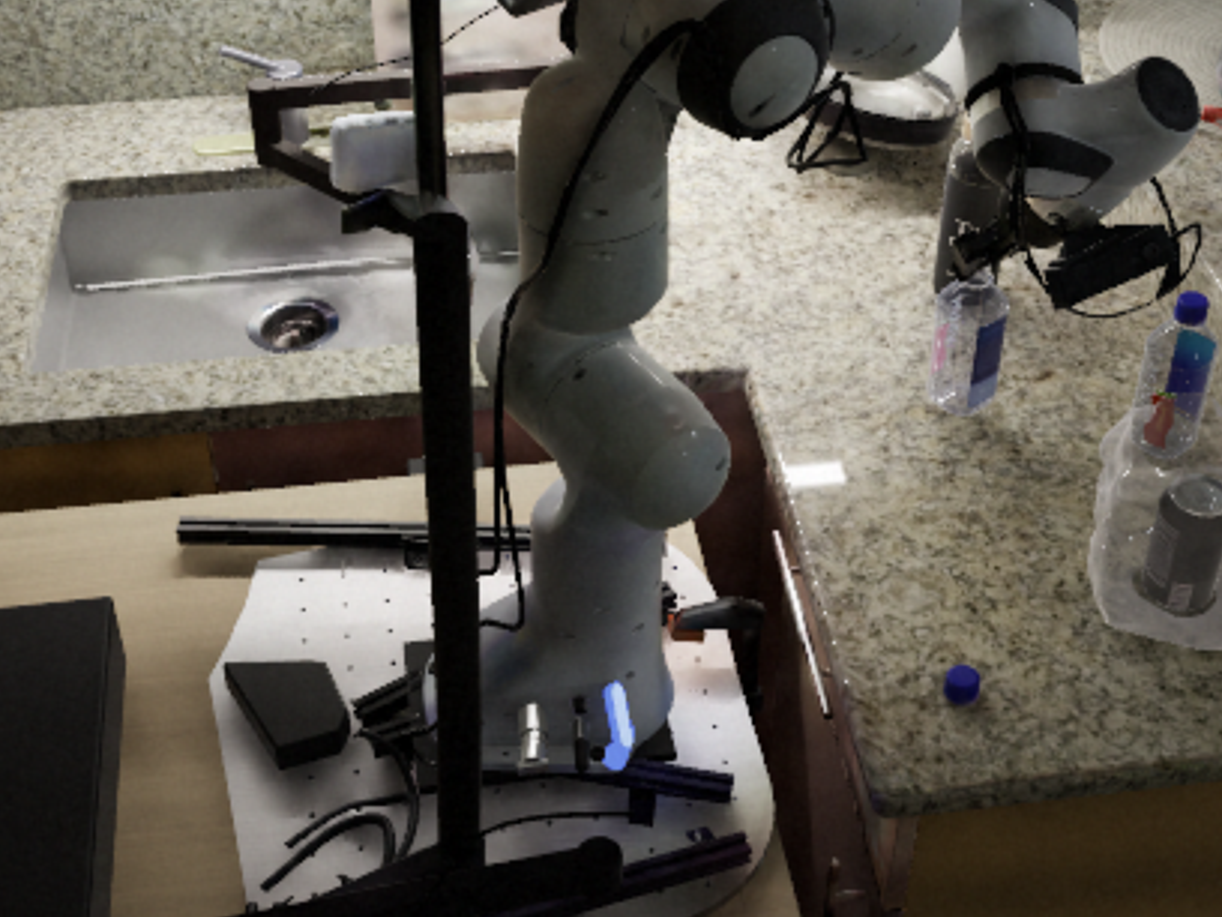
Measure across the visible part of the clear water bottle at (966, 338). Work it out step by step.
Actual size ≈ 7.1 cm
Edges: (931, 333), (1002, 344)
Size in pixels = √((1002 - 931)² + (344 - 333)²) = 72 px
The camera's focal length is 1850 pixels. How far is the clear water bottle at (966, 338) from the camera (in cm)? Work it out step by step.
Depth = focal length · actual size / size in pixels = 1850 · 7.1 / 72 = 182.4 cm
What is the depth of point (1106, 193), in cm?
158.3
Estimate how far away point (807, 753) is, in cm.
199.9
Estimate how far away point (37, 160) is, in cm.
231.1
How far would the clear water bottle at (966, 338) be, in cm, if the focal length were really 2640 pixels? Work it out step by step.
Depth = focal length · actual size / size in pixels = 2640 · 7.1 / 72 = 260.3 cm
